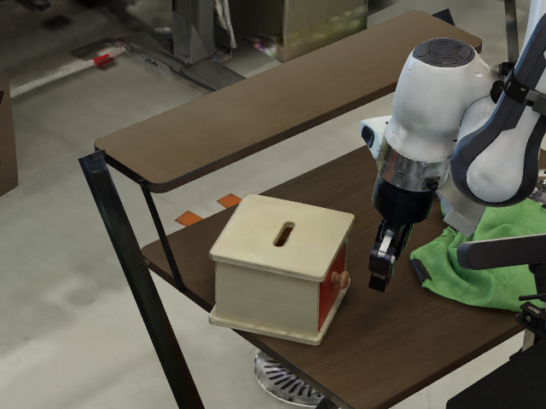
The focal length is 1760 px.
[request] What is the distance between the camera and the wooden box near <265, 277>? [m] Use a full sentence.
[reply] Along the camera's viewing axis, the wooden box near <265, 277> is 2.18 m out.
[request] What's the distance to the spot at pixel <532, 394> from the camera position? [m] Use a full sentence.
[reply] The z-distance from the camera to the spot at pixel <532, 394> is 2.09 m.
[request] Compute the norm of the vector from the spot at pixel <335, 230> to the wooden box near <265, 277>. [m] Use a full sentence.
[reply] Measured point to point, the spot at pixel <335, 230> and the wooden box near <265, 277> are 0.12 m apart.
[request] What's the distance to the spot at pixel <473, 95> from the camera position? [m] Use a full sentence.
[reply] The z-distance from the camera to the spot at pixel <473, 95> is 2.03 m.
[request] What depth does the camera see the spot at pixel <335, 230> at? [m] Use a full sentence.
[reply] The spot at pixel <335, 230> is at a depth of 2.24 m.
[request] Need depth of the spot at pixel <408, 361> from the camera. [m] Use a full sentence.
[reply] From the viewpoint of this photo, the spot at pixel <408, 361> is 2.19 m away.
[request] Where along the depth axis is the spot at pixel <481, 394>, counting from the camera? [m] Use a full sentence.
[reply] The estimated depth of the spot at pixel <481, 394> from the camera is 2.08 m.
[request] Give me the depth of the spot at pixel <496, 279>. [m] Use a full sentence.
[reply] The distance between the lens and the spot at pixel <496, 279> is 2.29 m.
